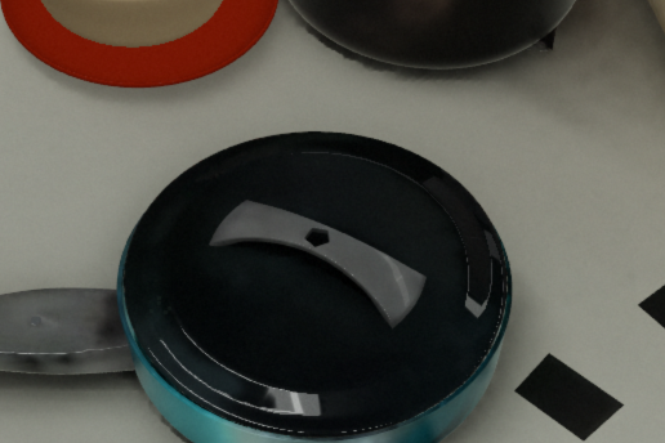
The true width of the frying pan lid is 11.0 cm.
Seen from the camera, the frying pan lid lies at a depth of 52.3 cm.
